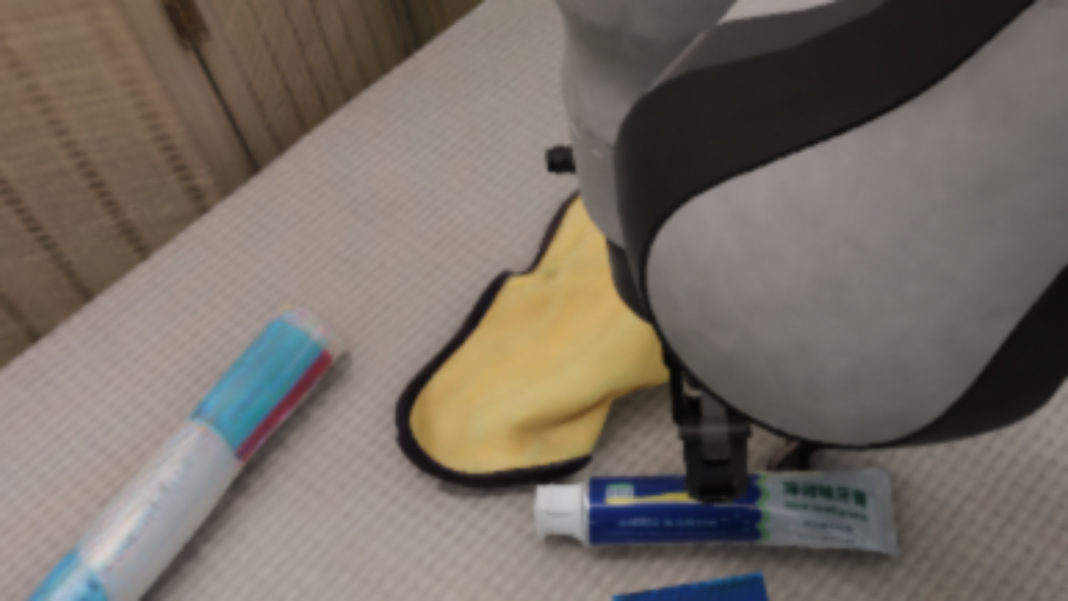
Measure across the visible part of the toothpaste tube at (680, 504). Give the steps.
Actual size ≈ 19.5 cm
Edge pixels: (536, 499), (893, 512)
Size in the image = √((893 - 536)² + (512 - 499)²) = 357 px
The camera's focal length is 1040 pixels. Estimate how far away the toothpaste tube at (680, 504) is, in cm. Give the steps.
Distance = focal length × actual size / size in the image = 1040 × 19.5 / 357 = 56.8 cm
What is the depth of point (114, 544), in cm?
55.9
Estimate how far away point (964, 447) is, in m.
0.596
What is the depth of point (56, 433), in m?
0.660
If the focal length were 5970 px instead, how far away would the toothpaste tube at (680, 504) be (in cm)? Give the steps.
Distance = focal length × actual size / size in the image = 5970 × 19.5 / 357 = 326.1 cm
